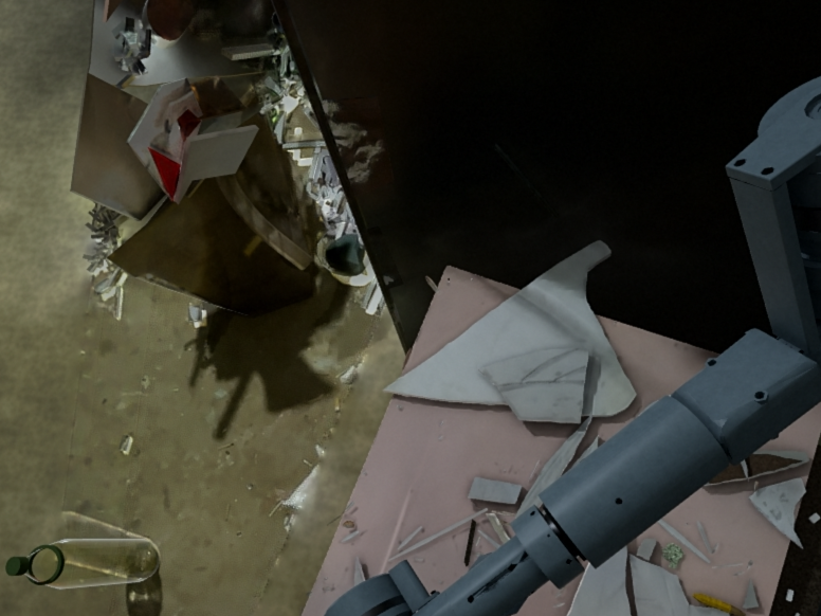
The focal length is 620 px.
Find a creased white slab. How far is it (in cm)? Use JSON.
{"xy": [539, 380], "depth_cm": 72.4}
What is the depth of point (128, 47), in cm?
142.6
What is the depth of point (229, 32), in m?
1.70
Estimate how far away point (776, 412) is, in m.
0.34
